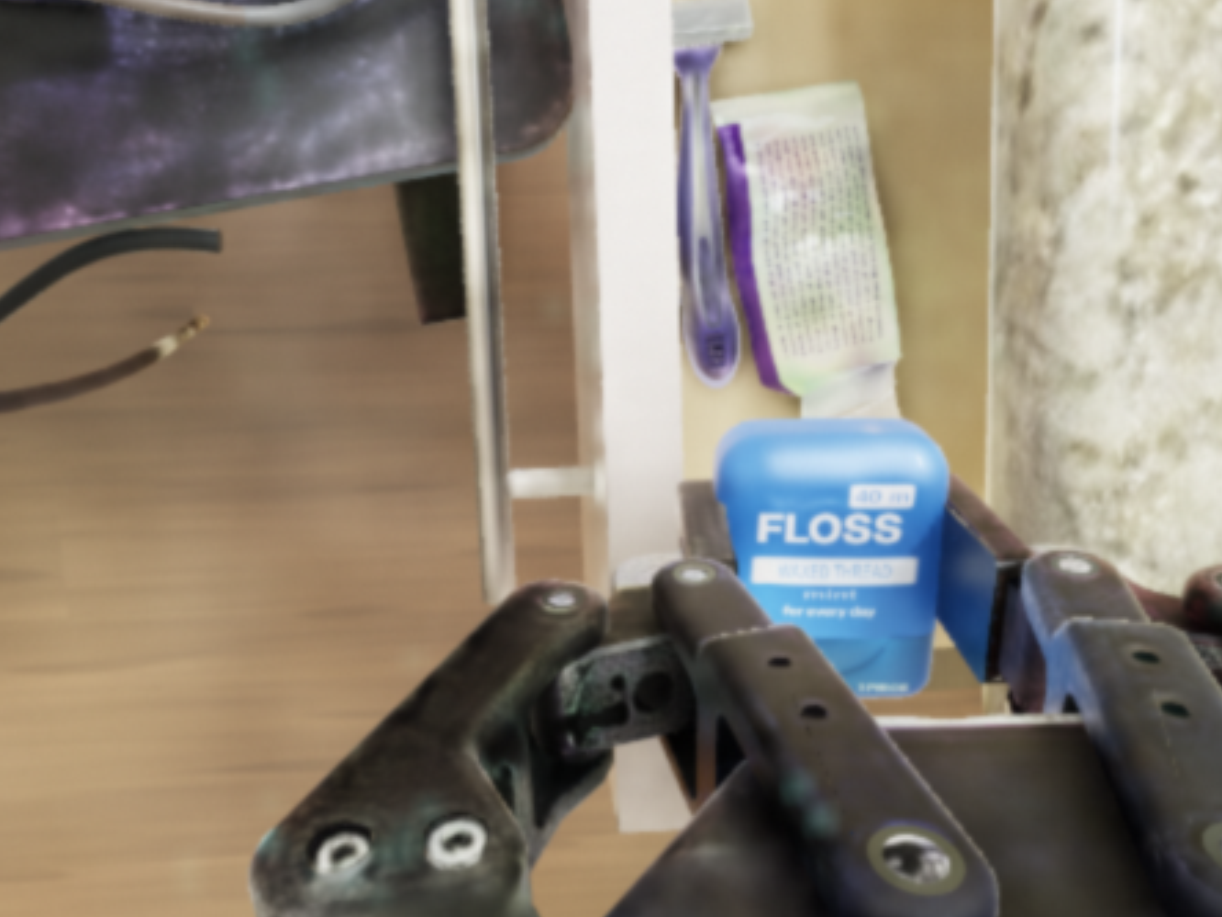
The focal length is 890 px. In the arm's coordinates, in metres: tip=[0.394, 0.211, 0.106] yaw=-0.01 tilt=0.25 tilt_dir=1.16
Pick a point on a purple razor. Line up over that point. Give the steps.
Purple razor: pixel (708, 15)
Going straight down, the gripper lands at: (681, 440)
Offset right in the picture ≈ 0.011 m
Offset up in the picture ≈ 0.143 m
Picture right, in the arm's axes = (cos(yaw), sin(yaw)) = (cos(-0.01), sin(-0.01)) = (1.000, -0.010)
Picture up, in the arm's axes = (-sin(yaw), cos(yaw)) = (0.010, 1.000)
Move = offset right * picture right + offset up * picture up = 0.011 * (1.000, -0.010) + 0.143 * (0.010, 1.000) = (0.012, 0.143) m
New position = tip + move = (0.394, 0.211) + (0.012, 0.143) = (0.406, 0.354) m
Distance to move = sqrt(0.012^2 + 0.143^2) = 0.144 m
Lined up already (within 0.02 m)? 0.144 >= 0.02, so no
